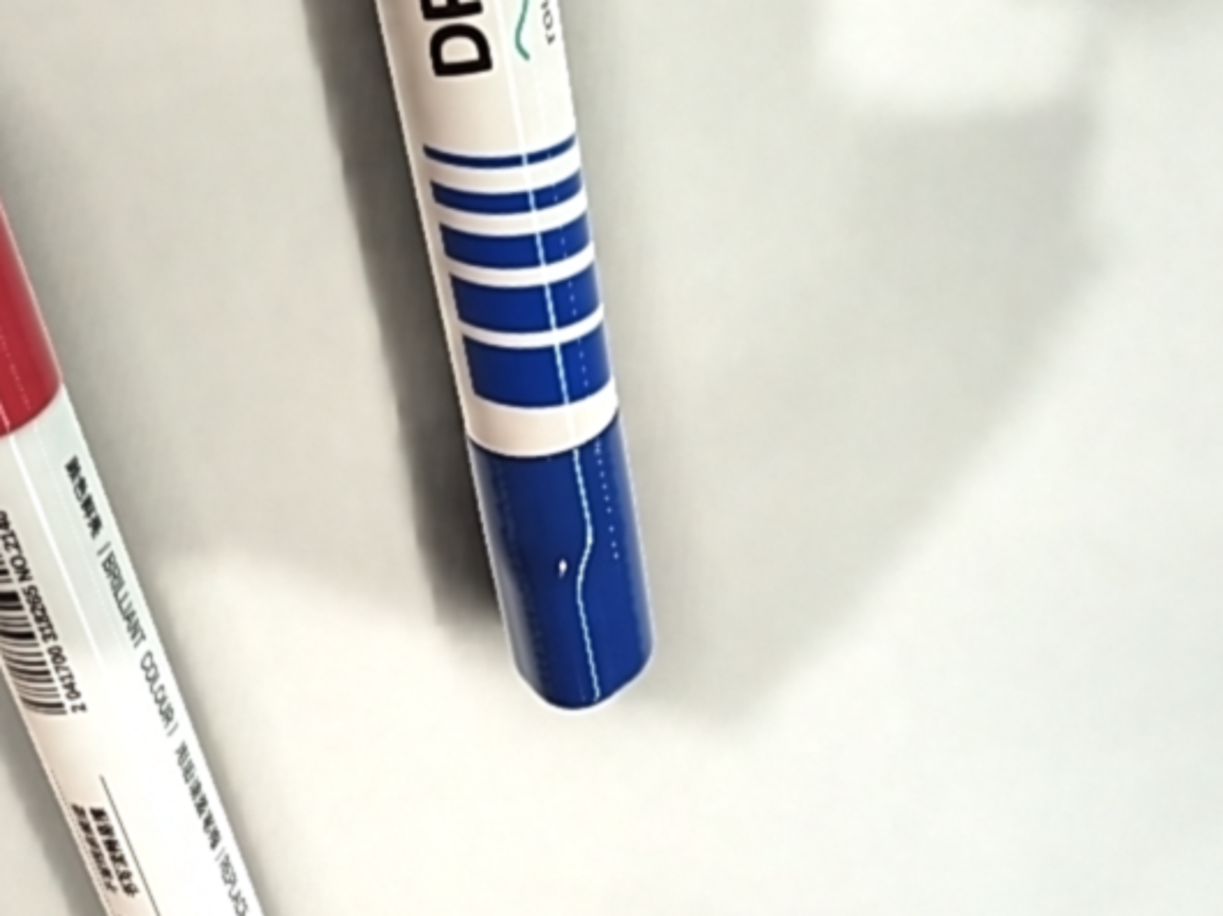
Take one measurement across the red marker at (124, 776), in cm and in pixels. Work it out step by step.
Real size ≈ 1.4 cm
Edge pixels: (60, 801), (198, 748)
Size in the image = √((198 − 60)² + (801 − 748)²) = 148 px
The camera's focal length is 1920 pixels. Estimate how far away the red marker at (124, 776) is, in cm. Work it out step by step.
Depth = focal length × real size / size in the image = 1920 × 1.4 / 148 = 18.2 cm
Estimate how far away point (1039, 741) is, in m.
0.236
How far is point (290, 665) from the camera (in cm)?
20.3
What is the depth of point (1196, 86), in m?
0.192
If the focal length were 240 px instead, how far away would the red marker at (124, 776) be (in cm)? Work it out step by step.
Depth = focal length × real size / size in the image = 240 × 1.4 / 148 = 2.3 cm
